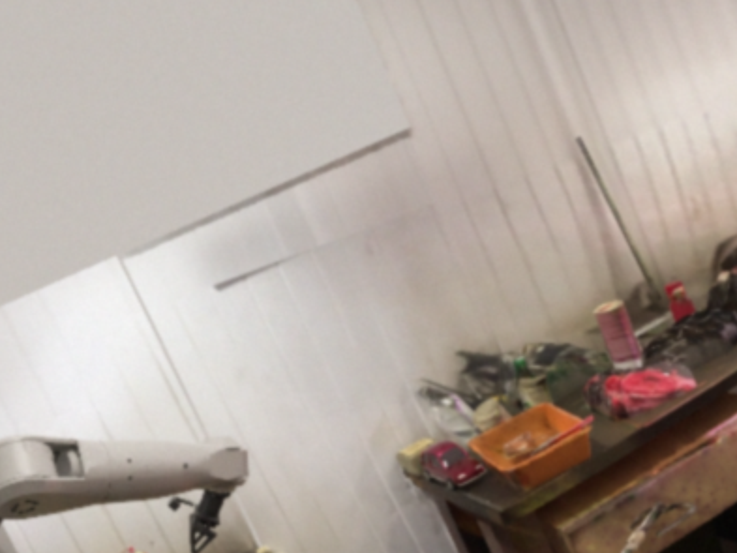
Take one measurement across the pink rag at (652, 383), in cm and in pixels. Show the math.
Physical span ≈ 18.5 cm
Endpoints: (622, 398), (688, 367)
Apparent span = √((688 − 622)² + (398 − 367)²) = 73 px
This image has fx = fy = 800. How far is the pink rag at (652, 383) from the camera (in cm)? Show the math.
Distance from the camera = focal length × physical span ÷ apparent span = 800 × 18.5 ÷ 73 = 202.7 cm
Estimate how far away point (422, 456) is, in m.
2.249
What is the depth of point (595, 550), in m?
1.900
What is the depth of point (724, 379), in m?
2.053
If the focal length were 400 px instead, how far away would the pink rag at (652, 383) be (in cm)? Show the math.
Distance from the camera = focal length × physical span ÷ apparent span = 400 × 18.5 ÷ 73 = 101.4 cm
